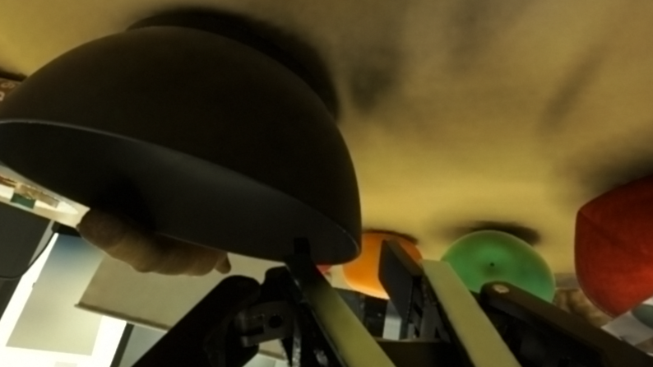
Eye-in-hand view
Prompt: how much further does the gripper need to advance to be level with the surface at 105,229
(Unit: millimetres)
Response: 32

Prompt: How far is the surface at 164,208 in front of your fingers, counting only the direction they point in millimetres?
Response: 77

Prompt: How far up or down in the gripper frame must the TCP shift to be aligned with the surface at 105,229 in millimetres? Use signs: + is up.
Response: +2

Prompt: From the wrist cam's point of view, where is the surface at 164,208 relative to the gripper's aim, horizontally and vertically in millimetres? Count right and up as positive.
Response: -112, +1

